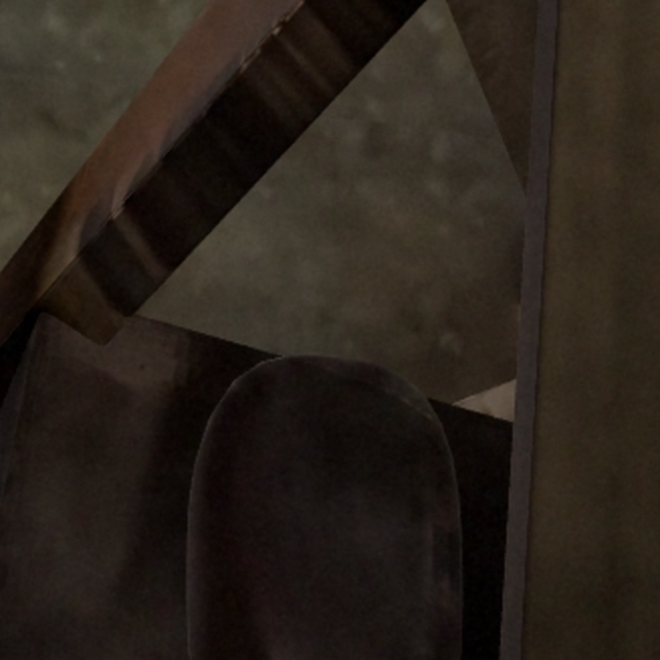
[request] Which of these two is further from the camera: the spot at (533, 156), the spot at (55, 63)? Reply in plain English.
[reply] Measured from the camera, the farther of the spot at (533, 156) and the spot at (55, 63) is the spot at (55, 63).
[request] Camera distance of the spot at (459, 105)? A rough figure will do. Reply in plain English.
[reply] The camera's distance to the spot at (459, 105) comes out to 2.3 m.
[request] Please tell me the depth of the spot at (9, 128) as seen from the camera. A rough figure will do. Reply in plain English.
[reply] Looking through the camera, the spot at (9, 128) is about 2.2 m away.
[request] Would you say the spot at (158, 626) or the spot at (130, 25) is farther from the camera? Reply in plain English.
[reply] Of the spot at (158, 626) and the spot at (130, 25), the more remote from the camera is the spot at (130, 25).
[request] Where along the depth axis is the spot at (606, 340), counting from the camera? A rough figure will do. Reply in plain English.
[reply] The spot at (606, 340) appears at a camera distance of 1.0 m.
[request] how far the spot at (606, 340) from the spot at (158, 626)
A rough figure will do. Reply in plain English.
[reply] Measured in 3D, the distance from the spot at (606, 340) to the spot at (158, 626) is 0.9 m.
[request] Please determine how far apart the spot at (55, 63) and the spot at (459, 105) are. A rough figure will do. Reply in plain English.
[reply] The spot at (55, 63) and the spot at (459, 105) are 0.2 m apart.
